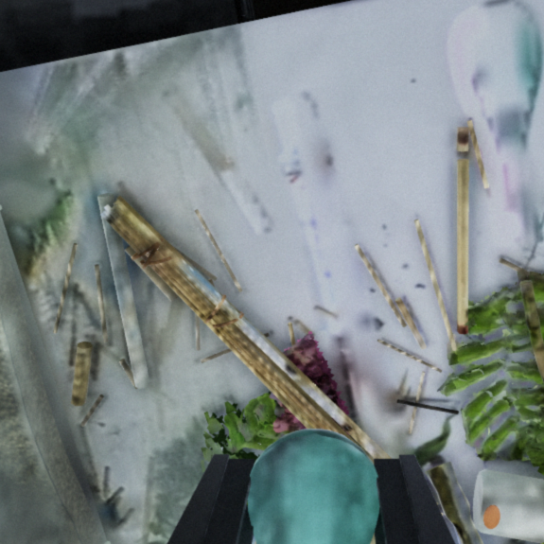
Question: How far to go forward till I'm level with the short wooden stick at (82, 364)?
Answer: Roughly 18.3 cm.

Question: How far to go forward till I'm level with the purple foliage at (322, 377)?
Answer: Roughly 18.3 cm.

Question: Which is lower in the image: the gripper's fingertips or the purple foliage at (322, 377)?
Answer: The gripper's fingertips are lower in the image.

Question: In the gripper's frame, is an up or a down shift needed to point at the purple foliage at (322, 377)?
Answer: In gripper coordinates, the vertical direction toward the purple foliage at (322, 377) is down.

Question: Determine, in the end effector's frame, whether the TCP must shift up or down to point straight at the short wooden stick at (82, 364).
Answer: For pointing at the short wooden stick at (82, 364), the required vertical shift in the gripper frame is down.

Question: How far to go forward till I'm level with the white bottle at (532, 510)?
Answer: Roughly 16.9 cm.

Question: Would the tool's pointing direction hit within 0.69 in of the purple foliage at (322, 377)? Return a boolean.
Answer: false

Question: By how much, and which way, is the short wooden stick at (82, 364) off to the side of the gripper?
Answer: 14.1 cm left to line up with the short wooden stick at (82, 364).

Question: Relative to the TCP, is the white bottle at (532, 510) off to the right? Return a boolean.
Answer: true

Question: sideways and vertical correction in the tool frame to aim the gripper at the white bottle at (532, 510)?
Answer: The sideways and vertical offset from the gripper's axis to the white bottle at (532, 510) is 12.4 cm right and 11.0 cm down.

